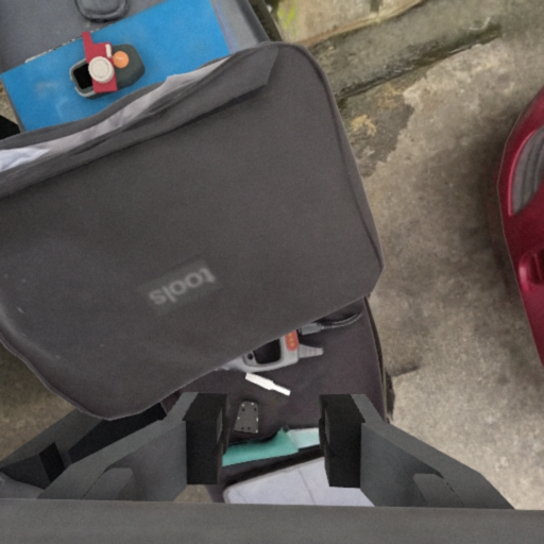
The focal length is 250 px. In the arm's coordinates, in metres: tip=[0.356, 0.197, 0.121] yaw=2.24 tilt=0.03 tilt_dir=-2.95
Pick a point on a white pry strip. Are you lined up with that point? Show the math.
White pry strip: at (257, 380)
Where the gripper would land: (274, 339)
Offset right in the picture ≈ -0.018 m
Offset up in the picture ≈ -0.075 m
Picture right, in the arm's axes = (cos(yaw), sin(yaw)) = (cos(2.24), sin(2.24)) = (-0.620, 0.784)
Picture up, in the arm's axes = (-sin(yaw), cos(yaw)) = (-0.784, -0.620)
Move = offset right × picture right + offset up × picture up = -0.018 × (-0.620, 0.784) + (-0.075) × (-0.784, -0.620) = (0.070, 0.032) m
New position = tip + move = (0.356, 0.197) + (0.070, 0.032) = (0.426, 0.229) m
Length of the move = √(0.070² + 0.032²) = 0.077 m
Lined up (within 0.02 m)? 0.077 ≥ 0.02, so no
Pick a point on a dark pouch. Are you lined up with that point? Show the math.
Dark pouch: at (116, 221)
Where the gripper would land: (274, 339)
Offset right in the picture ≈ -0.073 m
Offset up in the picture ≈ 0.070 m
Picture right, in the arm's axes = (cos(yaw), sin(yaw)) = (cos(2.24), sin(2.24)) = (-0.620, 0.784)
Picture up, in the arm's axes = (-sin(yaw), cos(yaw)) = (-0.784, -0.620)
Move = offset right × picture right + offset up × picture up = -0.073 × (-0.620, 0.784) + 0.070 × (-0.784, -0.620) = (-0.010, -0.101) m
New position = tip + move = (0.356, 0.197) + (-0.010, -0.101) = (0.346, 0.096) m
Length of the move = √((-0.010)² + (-0.101)²) = 0.101 m
Lined up (within 0.02 m)? 0.101 ≥ 0.02, so no
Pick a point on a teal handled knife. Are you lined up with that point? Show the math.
Teal handled knife: at (284, 439)
Where the gripper would land: (274, 339)
Offset right in the picture ≈ 0.011 m
Offset up in the picture ≈ -0.133 m
Picture right, in the arm's axes = (cos(yaw), sin(yaw)) = (cos(2.24), sin(2.24)) = (-0.620, 0.784)
Picture up, in the arm's axes = (-sin(yaw), cos(yaw)) = (-0.784, -0.620)
Move = offset right × picture right + offset up × picture up = 0.011 × (-0.620, 0.784) + (-0.133) × (-0.784, -0.620) = (0.097, 0.091) m
New position = tip + move = (0.356, 0.197) + (0.097, 0.091) = (0.453, 0.288) m
Length of the move = √(0.097² + 0.091²) = 0.133 m
Lined up (within 0.02 m)? 0.133 ≥ 0.02, so no
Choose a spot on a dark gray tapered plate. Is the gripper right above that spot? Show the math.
Dark gray tapered plate: at (245, 417)
Where the gripper would land: (274, 339)
Offset right in the picture ≈ -0.031 m
Offset up in the picture ≈ -0.115 m
Picture right, in the arm's axes = (cos(yaw), sin(yaw)) = (cos(2.24), sin(2.24)) = (-0.620, 0.784)
Picture up, in the arm's axes = (-sin(yaw), cos(yaw)) = (-0.784, -0.620)
Move = offset right × picture right + offset up × picture up = -0.031 × (-0.620, 0.784) + (-0.115) × (-0.784, -0.620) = (0.109, 0.047) m
New position = tip + move = (0.356, 0.197) + (0.109, 0.047) = (0.465, 0.244) m
Length of the move = √(0.109² + 0.047²) = 0.119 m
Lined up (within 0.02 m)? 0.119 ≥ 0.02, so no
